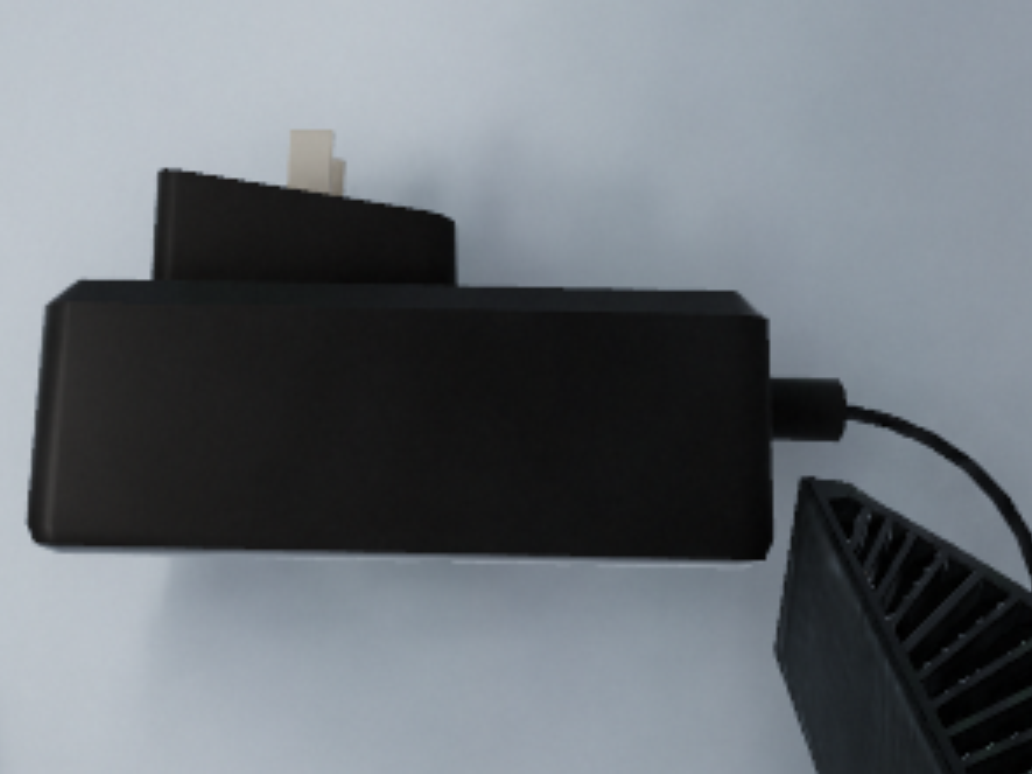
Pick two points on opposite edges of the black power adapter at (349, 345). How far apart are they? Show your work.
Real span ≈ 8.5 cm
Edge pixels: (42, 339), (769, 354)
Span in the image = sqrt((769 - 42)^2 + (354 - 339)^2) = 727 px
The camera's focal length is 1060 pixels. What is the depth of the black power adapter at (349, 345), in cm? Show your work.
Distance from the camera = focal length * real span / span in the image = 1060 * 8.5 / 727 = 12.4 cm
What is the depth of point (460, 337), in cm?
12.3
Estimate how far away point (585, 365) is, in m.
0.12
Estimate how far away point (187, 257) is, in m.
0.14
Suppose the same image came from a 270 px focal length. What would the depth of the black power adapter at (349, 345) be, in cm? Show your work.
Distance from the camera = focal length * real span / span in the image = 270 * 8.5 / 727 = 3.2 cm
